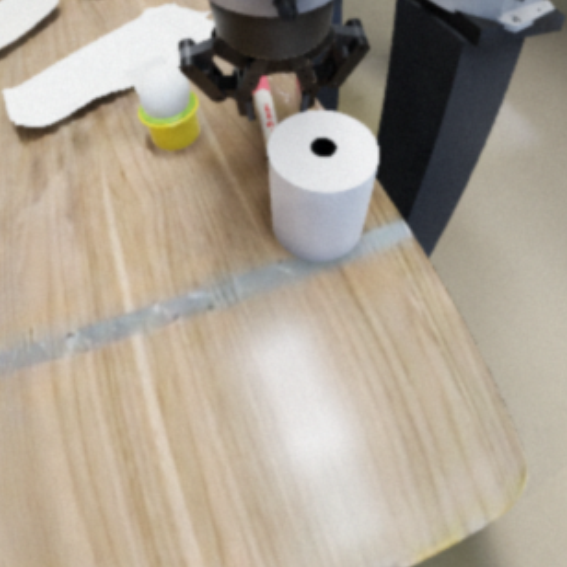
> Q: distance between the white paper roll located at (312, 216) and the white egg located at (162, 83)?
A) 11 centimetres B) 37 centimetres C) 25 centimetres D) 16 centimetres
D
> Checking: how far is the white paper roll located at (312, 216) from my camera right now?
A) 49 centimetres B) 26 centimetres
B
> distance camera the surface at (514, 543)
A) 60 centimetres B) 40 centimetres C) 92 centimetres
C
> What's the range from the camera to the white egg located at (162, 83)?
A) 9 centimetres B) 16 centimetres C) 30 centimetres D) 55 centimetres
C
